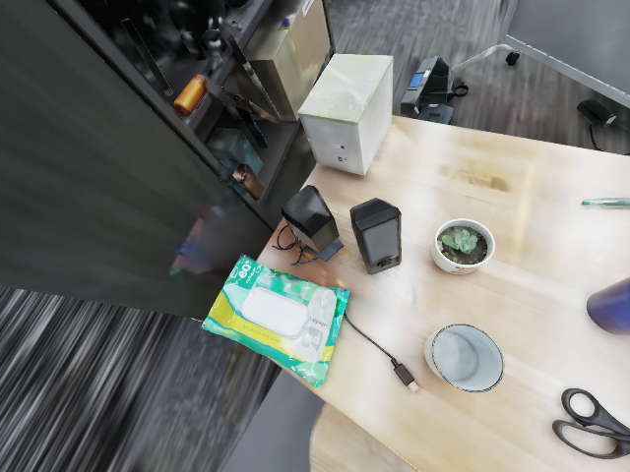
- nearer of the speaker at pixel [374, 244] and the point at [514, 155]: speaker at pixel [374, 244]
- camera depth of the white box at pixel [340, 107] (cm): 46
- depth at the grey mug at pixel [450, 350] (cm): 40
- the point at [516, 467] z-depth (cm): 34
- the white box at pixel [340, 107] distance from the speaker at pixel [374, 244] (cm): 25
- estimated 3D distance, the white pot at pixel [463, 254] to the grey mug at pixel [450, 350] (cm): 15
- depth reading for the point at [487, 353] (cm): 35
